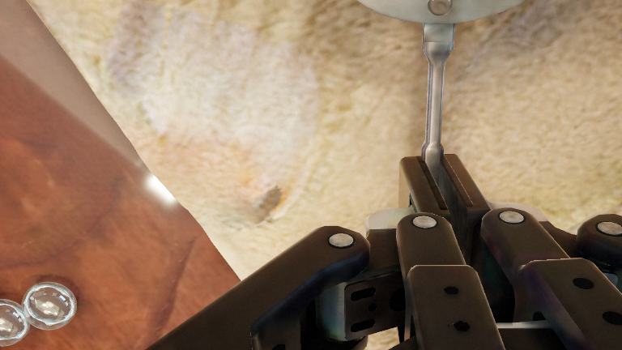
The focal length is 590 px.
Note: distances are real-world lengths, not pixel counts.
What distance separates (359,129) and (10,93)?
0.365 ft

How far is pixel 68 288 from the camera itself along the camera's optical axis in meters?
0.22

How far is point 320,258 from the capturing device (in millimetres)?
115

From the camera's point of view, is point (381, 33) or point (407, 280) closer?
point (407, 280)

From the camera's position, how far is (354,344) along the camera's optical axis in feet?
0.41

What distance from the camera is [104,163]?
199 millimetres

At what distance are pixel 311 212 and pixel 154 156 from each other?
0.180 ft

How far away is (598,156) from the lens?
0.20m

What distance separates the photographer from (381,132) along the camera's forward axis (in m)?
0.19

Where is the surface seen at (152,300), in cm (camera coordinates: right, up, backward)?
(-6.0, -4.8, -22.5)

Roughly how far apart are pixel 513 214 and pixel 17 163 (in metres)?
0.16

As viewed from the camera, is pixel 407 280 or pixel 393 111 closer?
pixel 407 280

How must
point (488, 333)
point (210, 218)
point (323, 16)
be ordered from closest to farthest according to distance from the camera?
1. point (488, 333)
2. point (323, 16)
3. point (210, 218)

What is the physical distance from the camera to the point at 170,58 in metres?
0.18

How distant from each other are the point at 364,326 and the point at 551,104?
0.350 ft

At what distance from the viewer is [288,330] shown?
0.10 metres

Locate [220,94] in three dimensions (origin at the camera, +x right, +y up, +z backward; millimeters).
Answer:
(-28, 25, -183)
